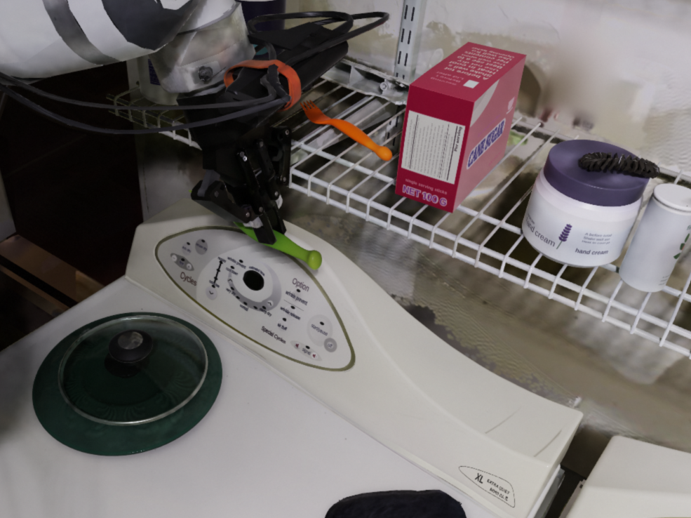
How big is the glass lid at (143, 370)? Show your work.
Real span ~ 18.7 cm
Opposite edges: (58, 370), (206, 370)
Span in pixels = 206 - 58 = 148 px
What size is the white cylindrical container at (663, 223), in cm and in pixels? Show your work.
Real span ~ 9.8 cm
Opposite edges: (633, 288), (684, 186)
Span in pixels = sqrt((684 - 633)**2 + (288 - 186)**2) = 114 px
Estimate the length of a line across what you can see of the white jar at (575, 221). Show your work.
Real span ~ 9.4 cm
Opposite edges: (527, 208), (629, 236)
Span in pixels = sqrt((629 - 527)**2 + (236 - 208)**2) = 106 px
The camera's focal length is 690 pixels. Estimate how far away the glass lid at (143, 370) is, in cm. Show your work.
Distance from the camera = focal length * real span / span in pixels = 690 * 18.7 / 148 = 87.2 cm
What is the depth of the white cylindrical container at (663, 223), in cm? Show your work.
Distance from the camera = focal length * real span / span in pixels = 690 * 9.8 / 114 = 59.3 cm
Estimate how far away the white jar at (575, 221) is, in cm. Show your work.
Distance from the camera = focal length * real span / span in pixels = 690 * 9.4 / 106 = 61.2 cm
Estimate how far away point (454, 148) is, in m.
0.67
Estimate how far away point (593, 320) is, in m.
1.01
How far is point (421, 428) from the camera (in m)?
0.82
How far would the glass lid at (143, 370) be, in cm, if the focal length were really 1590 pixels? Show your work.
Distance from the camera = focal length * real span / span in pixels = 1590 * 18.7 / 148 = 200.9 cm
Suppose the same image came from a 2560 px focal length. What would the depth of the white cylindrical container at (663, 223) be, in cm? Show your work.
Distance from the camera = focal length * real span / span in pixels = 2560 * 9.8 / 114 = 220.1 cm
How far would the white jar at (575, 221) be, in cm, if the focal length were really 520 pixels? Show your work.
Distance from the camera = focal length * real span / span in pixels = 520 * 9.4 / 106 = 46.1 cm
